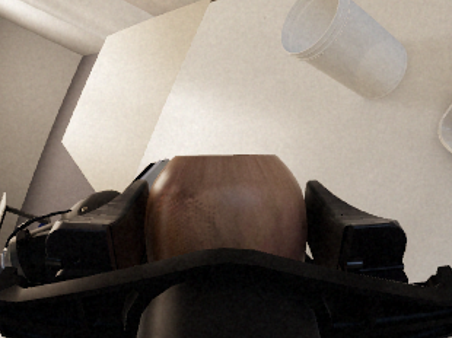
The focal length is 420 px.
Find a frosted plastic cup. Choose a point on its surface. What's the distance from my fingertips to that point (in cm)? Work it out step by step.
Where the fingertips would meet: pixel (226, 201), depth ~ 20.8 cm
Frosted plastic cup: pixel (371, 59), depth ~ 47.2 cm
Ahead = object depth - fingertip depth = 47.2 - 20.8 = 26.4 cm
Right of the fingertips ~ 16.9 cm
Down from the fingertips ~ -11.0 cm
Straight-line distance = sqrt(ahead**2 + right**2 + down**2) = sqrt(26.4**2 + 16.9**2 + (-11.0)**2) = 33.2 cm
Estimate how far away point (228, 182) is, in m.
0.17
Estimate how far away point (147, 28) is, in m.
1.71
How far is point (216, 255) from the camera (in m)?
0.11
